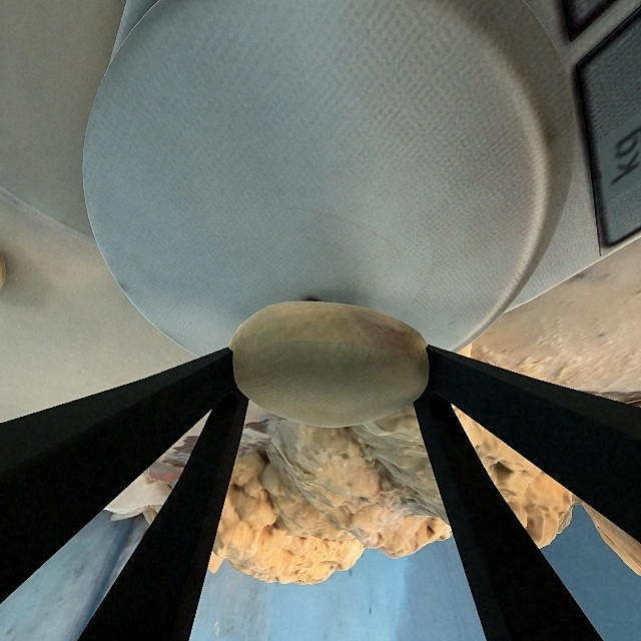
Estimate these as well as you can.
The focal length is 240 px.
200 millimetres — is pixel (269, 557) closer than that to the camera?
No
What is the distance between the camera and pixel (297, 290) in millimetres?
Approximately 86 millimetres.
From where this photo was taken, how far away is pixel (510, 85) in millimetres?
I'd say 49 millimetres.
